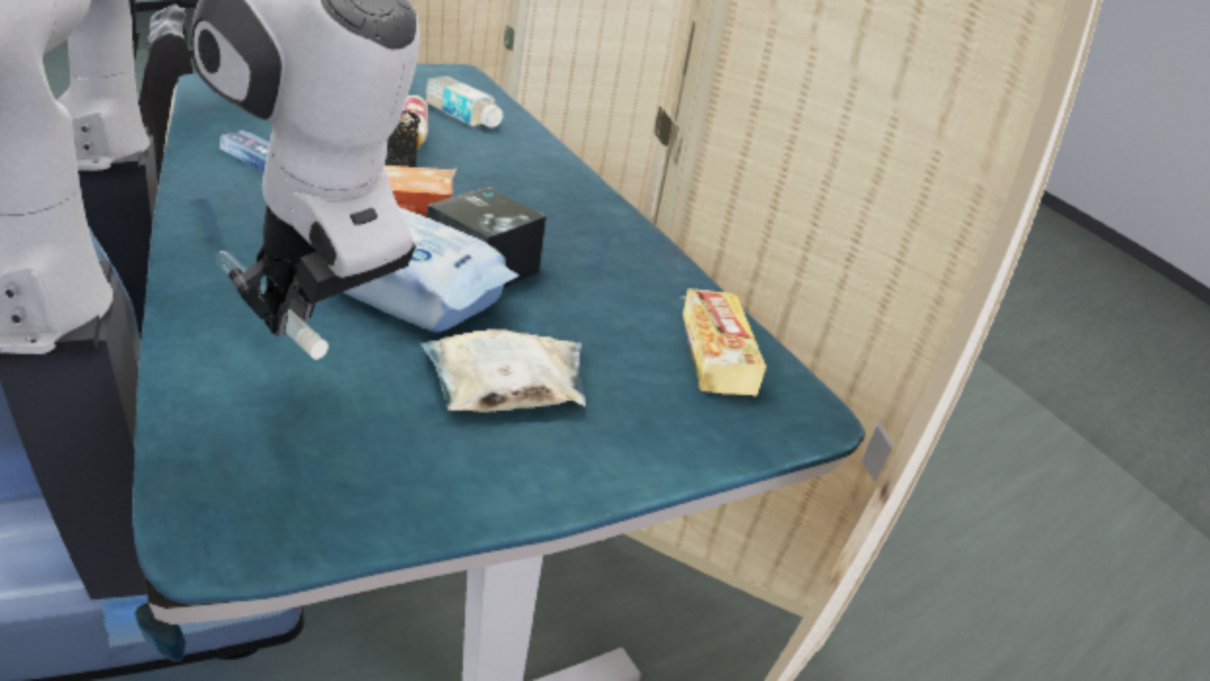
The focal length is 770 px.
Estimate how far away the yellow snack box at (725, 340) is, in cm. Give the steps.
Actual size: about 7.1 cm
Edge pixels: (690, 350), (752, 333)
Size in pixels = sqrt((752 - 690)^2 + (350 - 333)^2) = 64 px
Depth = focal length * actual size / size in pixels = 770 * 7.1 / 64 = 85.4 cm
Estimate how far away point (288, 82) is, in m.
0.468
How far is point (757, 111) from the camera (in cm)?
105.5
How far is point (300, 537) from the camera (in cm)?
54.2
